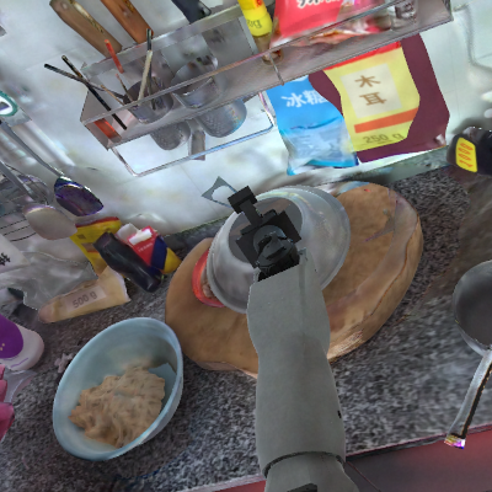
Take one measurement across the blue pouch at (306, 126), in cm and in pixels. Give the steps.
Actual span ≈ 12.7 cm
Edges: (279, 133), (342, 117)
Span in the image = √((342 − 279)² + (133 − 117)²) = 65 px
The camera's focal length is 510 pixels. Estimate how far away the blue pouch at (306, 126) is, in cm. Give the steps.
Depth = focal length × actual span / span in the image = 510 × 12.7 / 65 = 99.6 cm
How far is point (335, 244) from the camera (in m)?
0.984
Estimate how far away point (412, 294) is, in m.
1.014
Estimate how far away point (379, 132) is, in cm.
99.9
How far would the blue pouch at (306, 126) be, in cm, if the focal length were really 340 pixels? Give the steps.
Depth = focal length × actual span / span in the image = 340 × 12.7 / 65 = 66.4 cm
